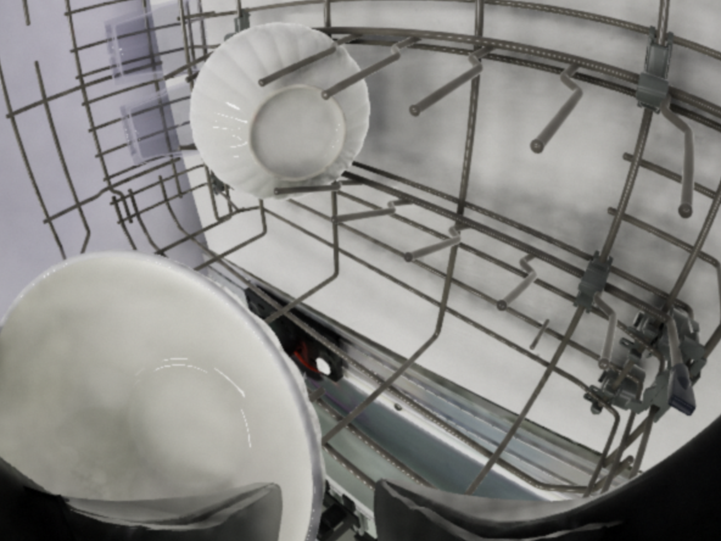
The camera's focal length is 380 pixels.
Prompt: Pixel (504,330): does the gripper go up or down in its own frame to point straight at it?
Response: down

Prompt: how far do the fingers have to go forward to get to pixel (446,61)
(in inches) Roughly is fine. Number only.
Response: 7

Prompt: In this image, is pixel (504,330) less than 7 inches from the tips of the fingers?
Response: no

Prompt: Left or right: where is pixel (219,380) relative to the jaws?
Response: left

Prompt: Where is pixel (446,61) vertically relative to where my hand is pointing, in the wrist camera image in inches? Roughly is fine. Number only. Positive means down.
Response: -6

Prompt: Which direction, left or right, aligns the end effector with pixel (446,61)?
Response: right

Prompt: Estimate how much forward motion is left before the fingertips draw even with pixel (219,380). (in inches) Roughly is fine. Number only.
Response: 2

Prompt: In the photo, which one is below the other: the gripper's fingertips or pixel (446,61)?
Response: the gripper's fingertips

